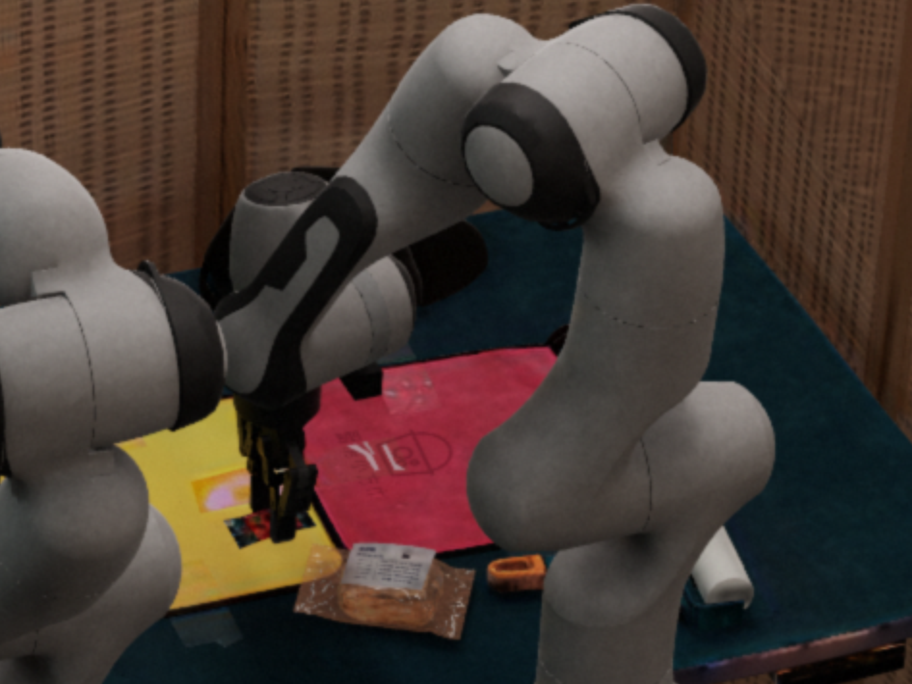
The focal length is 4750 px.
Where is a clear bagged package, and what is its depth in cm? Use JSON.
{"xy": [344, 592], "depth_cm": 412.2}
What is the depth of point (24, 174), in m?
3.38
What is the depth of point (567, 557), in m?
3.84
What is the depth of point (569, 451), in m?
3.69
